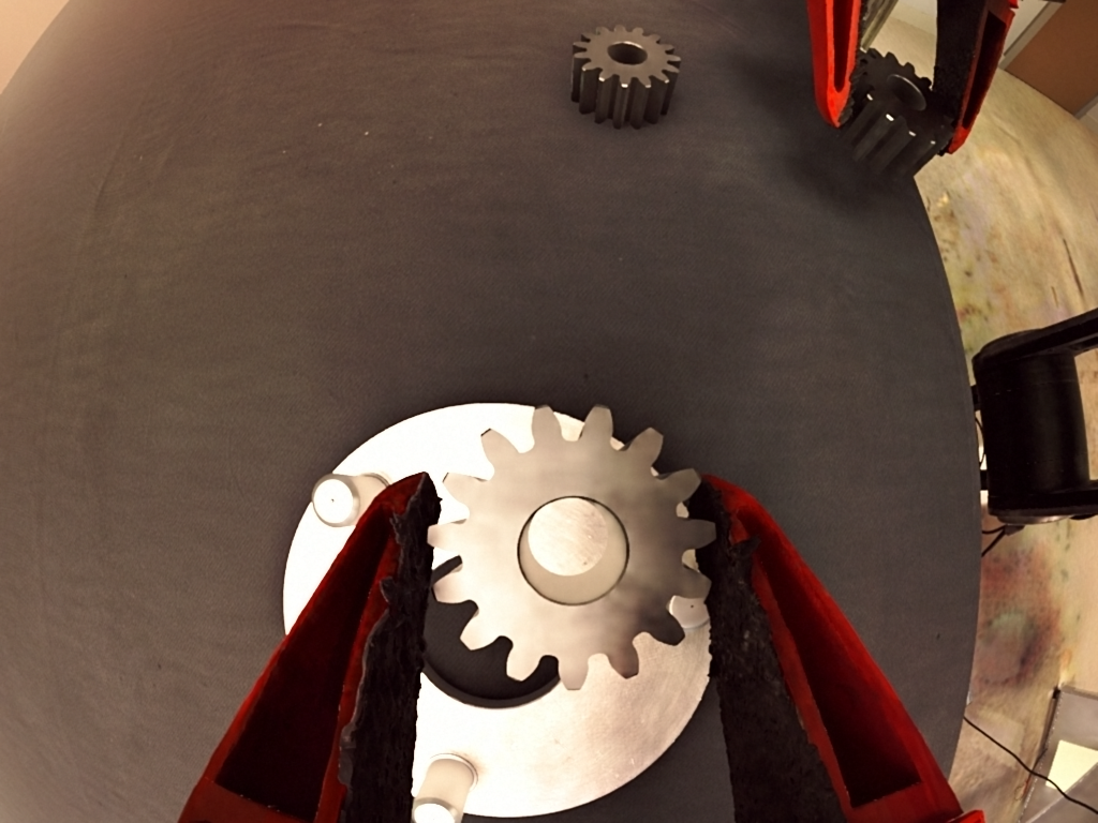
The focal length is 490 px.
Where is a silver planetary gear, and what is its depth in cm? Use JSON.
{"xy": [503, 555], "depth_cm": 6.5}
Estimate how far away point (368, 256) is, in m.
0.161
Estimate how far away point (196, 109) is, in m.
0.180
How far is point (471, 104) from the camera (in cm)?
17.4
